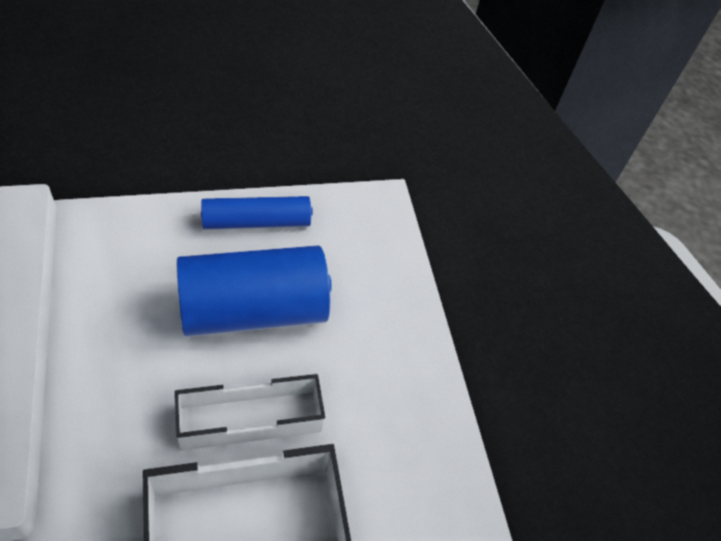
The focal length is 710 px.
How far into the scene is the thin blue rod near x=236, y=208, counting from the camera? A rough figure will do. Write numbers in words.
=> Thirty-two centimetres
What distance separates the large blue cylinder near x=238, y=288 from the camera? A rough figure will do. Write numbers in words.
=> Twenty-eight centimetres
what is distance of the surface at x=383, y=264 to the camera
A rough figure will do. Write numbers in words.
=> Thirty-three centimetres
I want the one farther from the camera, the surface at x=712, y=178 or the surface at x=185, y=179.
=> The surface at x=712, y=178
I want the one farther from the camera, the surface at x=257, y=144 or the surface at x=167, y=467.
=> The surface at x=257, y=144
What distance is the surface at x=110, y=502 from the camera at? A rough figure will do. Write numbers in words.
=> Twenty-five centimetres
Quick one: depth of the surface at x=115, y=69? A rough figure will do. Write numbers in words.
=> Thirty-nine centimetres
